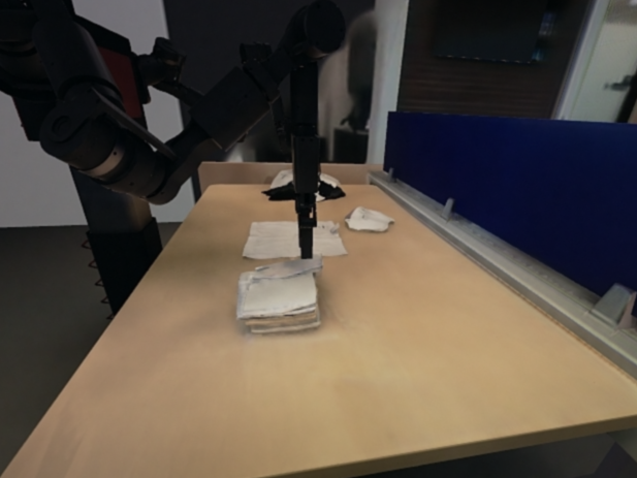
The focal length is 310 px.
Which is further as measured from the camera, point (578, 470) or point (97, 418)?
point (578, 470)

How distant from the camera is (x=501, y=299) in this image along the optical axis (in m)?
0.703

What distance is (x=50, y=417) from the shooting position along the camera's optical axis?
425 mm

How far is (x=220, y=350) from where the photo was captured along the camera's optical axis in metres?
0.545

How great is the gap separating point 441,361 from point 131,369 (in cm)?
51.9

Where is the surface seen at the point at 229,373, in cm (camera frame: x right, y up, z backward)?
(-14.2, -22.0, -49.7)

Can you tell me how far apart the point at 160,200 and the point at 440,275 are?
676 mm

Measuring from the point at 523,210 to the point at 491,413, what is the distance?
52.2cm

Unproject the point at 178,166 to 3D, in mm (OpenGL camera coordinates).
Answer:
(-196, 99, -454)

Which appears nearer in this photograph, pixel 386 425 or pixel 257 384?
pixel 386 425

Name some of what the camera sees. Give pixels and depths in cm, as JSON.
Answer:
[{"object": "crumpled white cloth", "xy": [368, 217], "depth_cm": 115.0}, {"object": "flat white towel", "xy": [257, 248], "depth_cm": 94.7}]

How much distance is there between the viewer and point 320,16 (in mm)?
421

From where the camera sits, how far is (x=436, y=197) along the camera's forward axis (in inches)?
45.99

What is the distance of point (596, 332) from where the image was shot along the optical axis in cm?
53.5

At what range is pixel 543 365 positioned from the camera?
0.509 m

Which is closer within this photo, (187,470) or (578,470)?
(187,470)

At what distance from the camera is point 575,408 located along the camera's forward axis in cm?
43.0

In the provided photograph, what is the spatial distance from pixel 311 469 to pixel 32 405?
5.007ft
